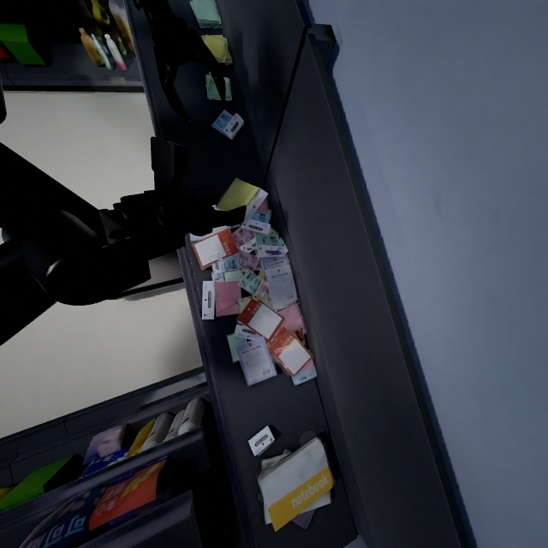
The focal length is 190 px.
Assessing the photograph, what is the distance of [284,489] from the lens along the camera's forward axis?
0.527 metres

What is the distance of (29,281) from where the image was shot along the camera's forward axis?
0.200 meters

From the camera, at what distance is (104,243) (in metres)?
0.222

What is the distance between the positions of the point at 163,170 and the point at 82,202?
30.47 inches

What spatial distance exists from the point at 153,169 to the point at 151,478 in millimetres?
841

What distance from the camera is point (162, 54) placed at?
416mm

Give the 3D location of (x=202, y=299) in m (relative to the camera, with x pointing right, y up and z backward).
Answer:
(-0.217, -0.077, -0.573)

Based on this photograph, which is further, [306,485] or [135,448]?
[135,448]

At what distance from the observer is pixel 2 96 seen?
33.6cm

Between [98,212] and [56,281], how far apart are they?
92.2 cm

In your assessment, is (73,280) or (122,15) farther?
(122,15)

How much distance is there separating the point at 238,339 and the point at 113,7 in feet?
7.301

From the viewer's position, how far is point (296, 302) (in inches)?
24.40

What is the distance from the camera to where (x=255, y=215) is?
0.623 meters

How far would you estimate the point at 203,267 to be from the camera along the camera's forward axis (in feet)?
1.889

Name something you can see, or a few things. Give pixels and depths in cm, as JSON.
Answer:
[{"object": "pink note pack", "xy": [292, 317], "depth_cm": 61.0}, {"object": "red white note pack", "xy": [270, 319], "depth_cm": 58.3}]

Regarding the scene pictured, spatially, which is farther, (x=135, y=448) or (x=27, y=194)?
(x=135, y=448)

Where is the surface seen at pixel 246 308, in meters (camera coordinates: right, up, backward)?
(-0.084, -0.105, -0.571)
